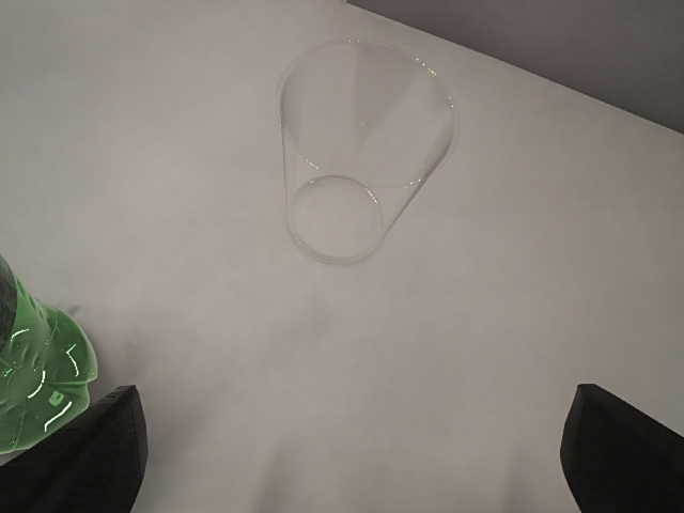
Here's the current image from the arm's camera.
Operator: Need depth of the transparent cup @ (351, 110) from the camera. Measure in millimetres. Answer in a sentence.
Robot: Relative to the camera, the transparent cup @ (351, 110) sits at a depth of 258 mm.
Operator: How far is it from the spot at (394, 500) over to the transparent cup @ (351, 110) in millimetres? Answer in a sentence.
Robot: Between the spot at (394, 500) and the transparent cup @ (351, 110), the distance is 185 mm.
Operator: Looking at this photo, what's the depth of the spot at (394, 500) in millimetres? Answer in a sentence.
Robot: Relative to the camera, the spot at (394, 500) sits at a depth of 239 mm.
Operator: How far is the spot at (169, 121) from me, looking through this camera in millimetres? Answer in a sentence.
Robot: Along the camera's viewing axis, the spot at (169, 121) is 304 mm out.
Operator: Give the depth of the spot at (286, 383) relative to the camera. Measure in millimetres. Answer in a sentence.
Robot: In camera coordinates, the spot at (286, 383) has a depth of 253 mm.
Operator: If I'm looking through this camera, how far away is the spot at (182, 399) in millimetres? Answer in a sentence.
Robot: The spot at (182, 399) has a depth from the camera of 243 mm.
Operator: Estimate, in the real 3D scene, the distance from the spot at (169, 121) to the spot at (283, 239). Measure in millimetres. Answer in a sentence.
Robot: The spot at (169, 121) and the spot at (283, 239) sit about 100 mm from each other.
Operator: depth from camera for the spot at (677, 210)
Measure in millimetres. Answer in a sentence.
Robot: In this image, the depth of the spot at (677, 210) is roughly 335 mm.
